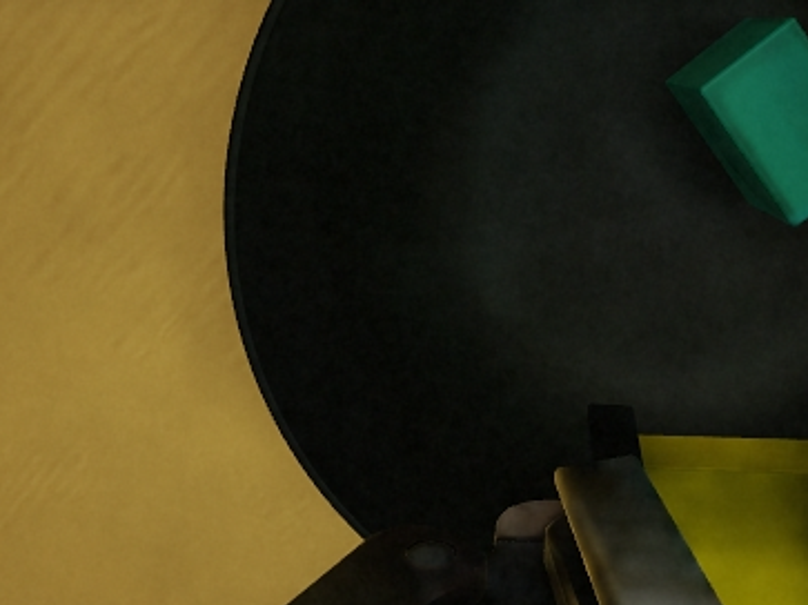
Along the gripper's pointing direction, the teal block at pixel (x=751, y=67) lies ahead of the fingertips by 6.9cm.
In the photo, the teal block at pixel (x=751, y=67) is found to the right of the gripper.
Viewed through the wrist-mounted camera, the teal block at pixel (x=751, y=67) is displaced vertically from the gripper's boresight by 5.2cm up.
